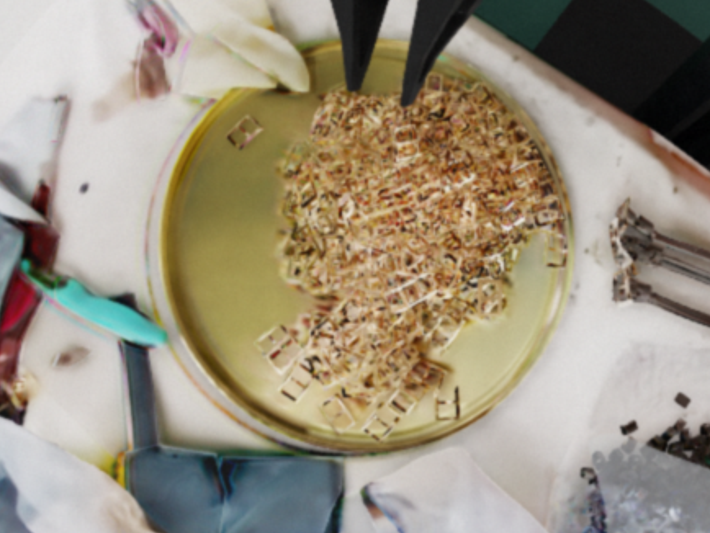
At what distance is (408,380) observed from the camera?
0.430 meters

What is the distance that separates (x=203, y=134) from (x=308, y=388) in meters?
0.229

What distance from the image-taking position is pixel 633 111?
3.152 feet

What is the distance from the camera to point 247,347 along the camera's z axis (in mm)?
448

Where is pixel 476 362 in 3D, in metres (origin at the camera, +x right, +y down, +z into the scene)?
(0.094, 0.076, 0.435)

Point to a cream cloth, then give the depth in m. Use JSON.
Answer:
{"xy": [211, 10], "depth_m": 0.487}

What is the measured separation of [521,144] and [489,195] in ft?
0.169

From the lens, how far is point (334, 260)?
450 millimetres

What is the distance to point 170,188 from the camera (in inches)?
18.13

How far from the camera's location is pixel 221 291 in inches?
17.91

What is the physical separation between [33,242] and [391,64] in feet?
1.198

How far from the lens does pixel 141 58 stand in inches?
19.20

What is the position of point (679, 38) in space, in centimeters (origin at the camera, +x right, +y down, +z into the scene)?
(67.0, -47.3, 97.7)

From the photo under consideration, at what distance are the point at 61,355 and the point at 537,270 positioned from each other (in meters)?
0.413

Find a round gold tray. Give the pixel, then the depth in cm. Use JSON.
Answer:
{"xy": [215, 224], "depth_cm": 46.3}

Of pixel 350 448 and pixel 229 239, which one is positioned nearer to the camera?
pixel 350 448

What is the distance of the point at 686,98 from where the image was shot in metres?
0.718

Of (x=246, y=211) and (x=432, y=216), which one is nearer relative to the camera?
(x=432, y=216)
